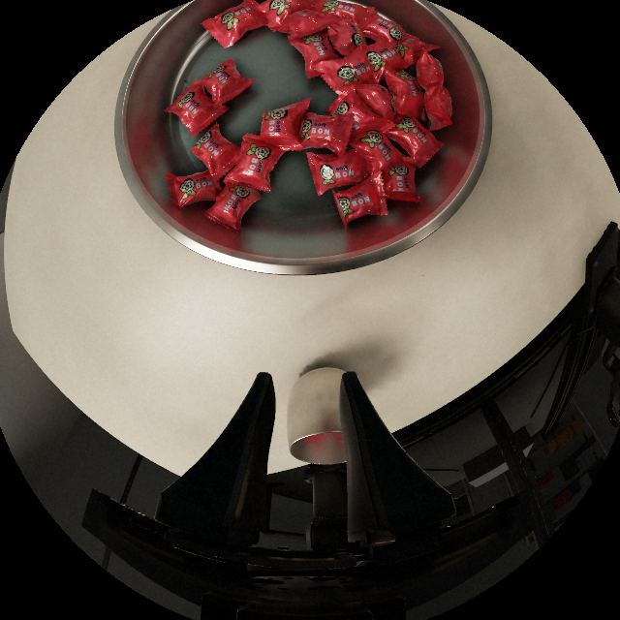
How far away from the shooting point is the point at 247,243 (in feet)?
0.416

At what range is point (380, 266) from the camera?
0.160m

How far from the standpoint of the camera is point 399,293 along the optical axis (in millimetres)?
170

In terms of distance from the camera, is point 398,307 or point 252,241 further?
point 398,307

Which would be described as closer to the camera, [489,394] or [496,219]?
[496,219]

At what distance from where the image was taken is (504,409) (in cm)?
32.4

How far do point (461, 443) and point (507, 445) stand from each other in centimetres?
18.6

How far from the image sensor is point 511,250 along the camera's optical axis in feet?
0.481

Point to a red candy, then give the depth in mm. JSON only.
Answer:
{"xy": [259, 163], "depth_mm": 108}

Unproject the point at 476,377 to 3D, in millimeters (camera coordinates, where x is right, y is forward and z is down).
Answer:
(210, 227, 85)

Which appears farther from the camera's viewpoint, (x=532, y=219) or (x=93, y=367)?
(x=93, y=367)

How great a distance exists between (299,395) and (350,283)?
0.323ft

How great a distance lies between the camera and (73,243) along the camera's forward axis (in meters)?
0.138

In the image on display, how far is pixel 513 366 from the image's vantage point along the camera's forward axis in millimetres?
274

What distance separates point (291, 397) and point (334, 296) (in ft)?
0.308

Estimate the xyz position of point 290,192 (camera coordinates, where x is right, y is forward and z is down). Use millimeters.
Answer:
(-13, 132, -75)

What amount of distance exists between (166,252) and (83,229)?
0.368ft

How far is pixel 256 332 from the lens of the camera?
189 millimetres
